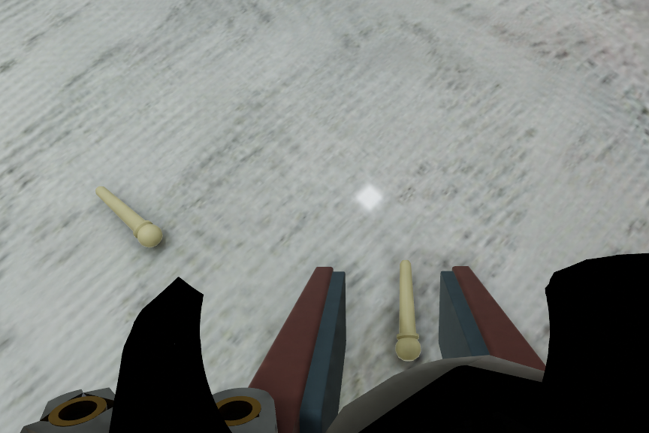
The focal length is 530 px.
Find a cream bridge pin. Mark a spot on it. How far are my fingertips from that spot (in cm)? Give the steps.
Where the fingertips would meet: at (392, 310), depth ≈ 13.0 cm
Cream bridge pin: at (412, 348), depth ≈ 14.7 cm
Forward = object depth − fingertip depth = 14.7 − 13.0 = 1.7 cm
Right of the fingertips ≈ 0.6 cm
Down from the fingertips ≈ 1.4 cm
Straight-line distance = √(forward² + right² + down²) = √(1.7² + 0.6² + 1.4²) = 2.3 cm
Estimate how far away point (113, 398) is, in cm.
6.4
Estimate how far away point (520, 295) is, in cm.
16.0
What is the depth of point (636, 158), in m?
0.178
